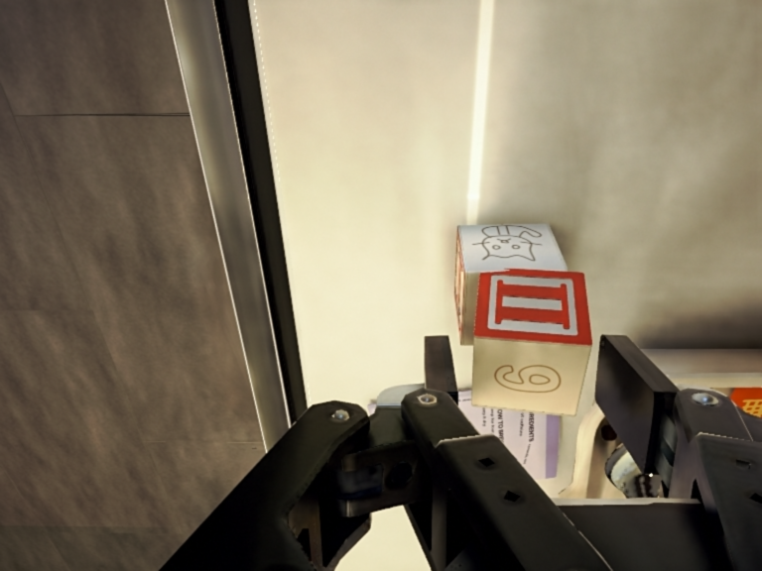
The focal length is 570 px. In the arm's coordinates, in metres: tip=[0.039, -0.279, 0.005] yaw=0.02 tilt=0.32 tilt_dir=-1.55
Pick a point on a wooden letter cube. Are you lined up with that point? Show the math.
Wooden letter cube: at (516, 254)
Spot straight below the gripper: (512, 336)
Gap right in the image ≈ 0.000 m
Gap up in the image ≈ 0.025 m
Image right, in the arm's axes = (cos(yaw), sin(yaw)) = (cos(0.02), sin(0.02)) = (1.000, 0.020)
Image up, in the arm's axes = (-sin(yaw), cos(yaw)) = (-0.020, 1.000)
Move = gap right * image right + gap up * image up = 0.000 * (1.000, 0.020) + 0.025 * (-0.020, 1.000) = (-0.001, 0.025) m
Target = tip + move = (0.039, -0.279) + (-0.001, 0.025) = (0.038, -0.254) m
Length of the move = sqrt((-0.001)^2 + 0.025^2) = 0.025 m
Lined up (within 0.02 m)? 0.025 >= 0.02, so no
